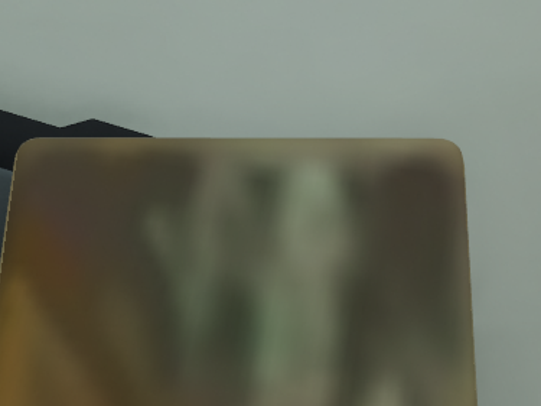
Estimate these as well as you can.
> the depth at the point at (38, 380)?
6.7 cm from the camera.
> From where this photo was taken, how far away is the point at (326, 189)?
Estimated at 7.6 cm.
> between the point at (352, 142) and the point at (231, 51) which is further from camera
Looks like the point at (231, 51).
> Please estimate how far the point at (352, 142) lies from the point at (38, 380).
Best guess: 5.1 cm.
> Find the distance between the point at (147, 2) and the point at (231, 51).
2.9 cm or so.
> Give the depth of the point at (199, 58) relative to the camera.
I'd say 17.0 cm.
> How far is the point at (199, 58) to the point at (289, 282)?
Just about 11.3 cm.
> Say whether the point at (289, 282) sits closer to the lens than the point at (147, 2) does. Answer yes or no.
Yes.
